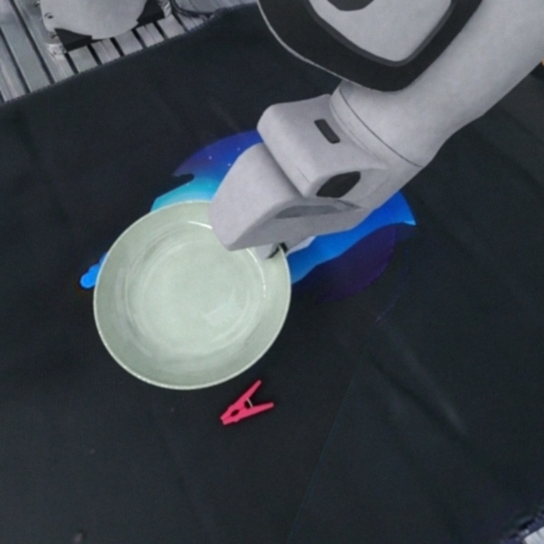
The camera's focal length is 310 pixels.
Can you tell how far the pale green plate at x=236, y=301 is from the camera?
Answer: 13in
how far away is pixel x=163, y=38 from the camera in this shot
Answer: 22in
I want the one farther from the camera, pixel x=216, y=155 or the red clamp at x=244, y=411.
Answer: Pixel x=216, y=155
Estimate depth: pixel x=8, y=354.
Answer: 14in
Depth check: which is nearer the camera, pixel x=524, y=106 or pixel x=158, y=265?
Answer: Pixel x=158, y=265
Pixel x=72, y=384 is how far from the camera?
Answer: 14in
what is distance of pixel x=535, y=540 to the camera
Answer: 12in
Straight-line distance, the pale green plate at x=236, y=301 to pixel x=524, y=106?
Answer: 22in
